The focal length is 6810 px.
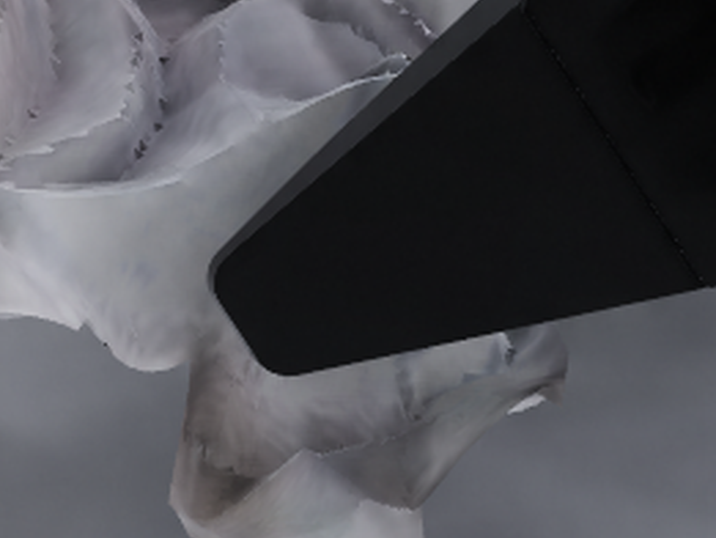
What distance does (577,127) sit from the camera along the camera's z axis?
1.799 feet

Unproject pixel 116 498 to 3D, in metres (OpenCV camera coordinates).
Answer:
(-0.022, 0.021, 0.619)

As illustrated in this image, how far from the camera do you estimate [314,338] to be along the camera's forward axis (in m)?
0.554

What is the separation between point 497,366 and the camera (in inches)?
22.53

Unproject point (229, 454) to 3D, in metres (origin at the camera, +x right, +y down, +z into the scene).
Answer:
(-0.011, 0.016, 0.586)

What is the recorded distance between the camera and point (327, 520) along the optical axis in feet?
1.842

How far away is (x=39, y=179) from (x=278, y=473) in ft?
0.105

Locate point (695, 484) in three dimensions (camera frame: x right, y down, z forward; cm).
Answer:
(3.1, 2.0, 62.6)

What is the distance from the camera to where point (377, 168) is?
54.9cm

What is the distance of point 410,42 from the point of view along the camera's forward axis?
580mm

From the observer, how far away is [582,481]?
62.5cm

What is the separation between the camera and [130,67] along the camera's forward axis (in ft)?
1.887

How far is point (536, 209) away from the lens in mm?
550
